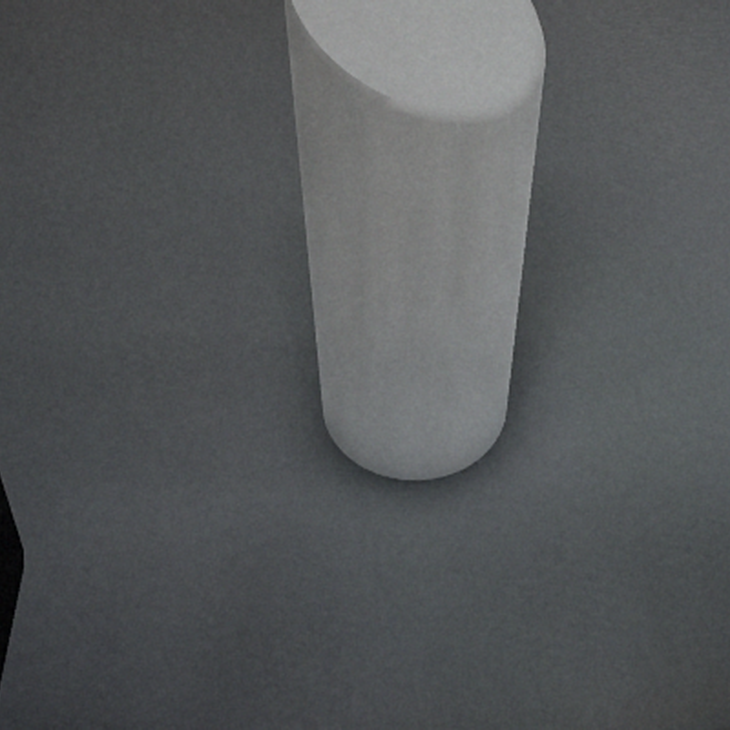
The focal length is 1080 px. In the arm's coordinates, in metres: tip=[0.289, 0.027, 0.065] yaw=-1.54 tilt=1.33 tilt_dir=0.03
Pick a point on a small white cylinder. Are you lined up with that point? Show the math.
Small white cylinder: pixel (457, 83)
Spot straight below the gripper: (425, 728)
Offset right in the picture ≈ 0.004 m
Offset up in the picture ≈ 0.050 m
Picture right, in the arm's axes = (cos(yaw), sin(yaw)) = (cos(-1.54), sin(-1.54)) = (0.031, -1.000)
Picture up, in the arm's axes = (-sin(yaw), cos(yaw)) = (1.000, 0.031)
Move = offset right · picture right + offset up · picture up = 0.004 · (0.031, -1.000) + 0.050 · (1.000, 0.031) = (0.050, -0.002) m
Target = tip + move = (0.289, 0.027) + (0.050, -0.002) = (0.339, 0.025) m
Length of the move = √(0.050² + (-0.002)²) = 0.050 m
Lined up (within 0.02 m)? 0.050 ≥ 0.02, so no
